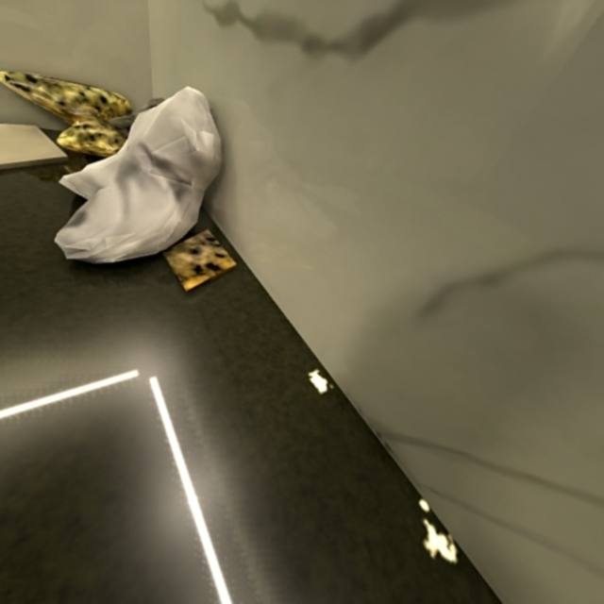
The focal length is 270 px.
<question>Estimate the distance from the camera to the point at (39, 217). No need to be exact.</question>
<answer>Roughly 0.25 m.</answer>
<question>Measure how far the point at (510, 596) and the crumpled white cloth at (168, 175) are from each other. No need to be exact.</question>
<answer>Roughly 0.37 m.</answer>
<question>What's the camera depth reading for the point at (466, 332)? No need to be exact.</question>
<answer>Roughly 0.12 m.</answer>
